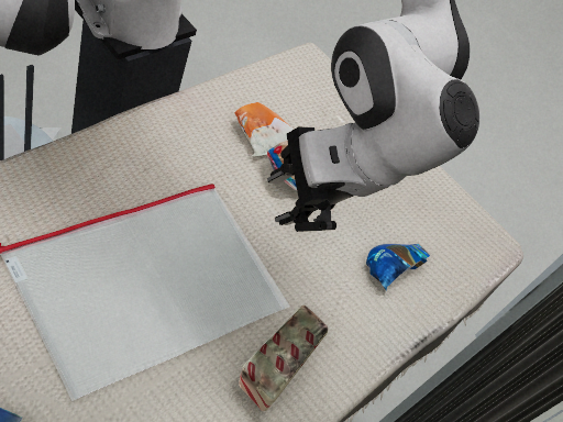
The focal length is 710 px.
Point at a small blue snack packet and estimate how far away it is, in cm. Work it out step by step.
Pixel: (400, 259)
Edges: (385, 244), (404, 271)
Apparent span = √((404 − 385)² + (271 − 244)²) = 33 px
Physical span ≈ 5.2 cm
Distance from the camera = focal length × physical span / apparent span = 710 × 5.2 / 33 = 111.9 cm
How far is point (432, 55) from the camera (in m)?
0.788
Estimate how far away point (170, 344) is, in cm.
93.6
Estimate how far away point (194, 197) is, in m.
1.089
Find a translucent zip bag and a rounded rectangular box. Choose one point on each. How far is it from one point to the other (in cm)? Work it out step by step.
Translucent zip bag: pixel (127, 317), depth ≈ 94.0 cm
Rounded rectangular box: pixel (290, 337), depth ≈ 94.6 cm
Offset in the image plane ≈ 21.9 cm
Depth offset = 94.6 − 94.0 = 0.6 cm
Distance = √(offset in the image plane² + depth offset²) = √(21.9² + 0.6²) = 21.9 cm
